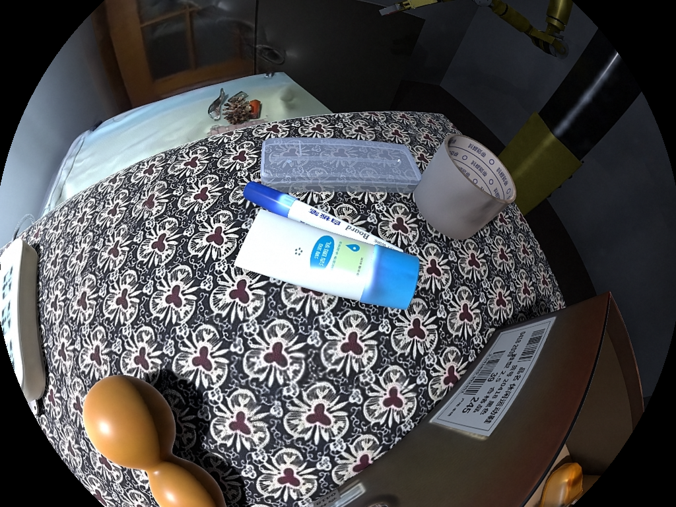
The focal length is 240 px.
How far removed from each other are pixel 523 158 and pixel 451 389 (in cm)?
58.1

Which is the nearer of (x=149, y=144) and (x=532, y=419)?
(x=532, y=419)

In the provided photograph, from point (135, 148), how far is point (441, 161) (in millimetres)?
540

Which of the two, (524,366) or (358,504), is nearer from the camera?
(358,504)

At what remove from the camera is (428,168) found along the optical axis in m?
0.191

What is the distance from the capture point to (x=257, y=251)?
0.505ft

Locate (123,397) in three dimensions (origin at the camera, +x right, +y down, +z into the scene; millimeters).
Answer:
(-102, 68, 65)

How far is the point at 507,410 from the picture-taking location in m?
0.076

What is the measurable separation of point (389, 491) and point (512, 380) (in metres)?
0.088

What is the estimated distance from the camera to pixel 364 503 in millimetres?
73

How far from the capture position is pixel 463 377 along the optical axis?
0.142 m

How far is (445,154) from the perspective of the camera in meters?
0.161

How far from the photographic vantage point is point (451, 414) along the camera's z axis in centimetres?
10.9

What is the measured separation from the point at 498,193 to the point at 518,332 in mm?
129

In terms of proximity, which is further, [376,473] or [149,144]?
[149,144]

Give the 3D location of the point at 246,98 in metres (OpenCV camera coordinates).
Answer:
(-0.212, -0.360, 0.440)

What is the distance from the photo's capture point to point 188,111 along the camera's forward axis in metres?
0.395
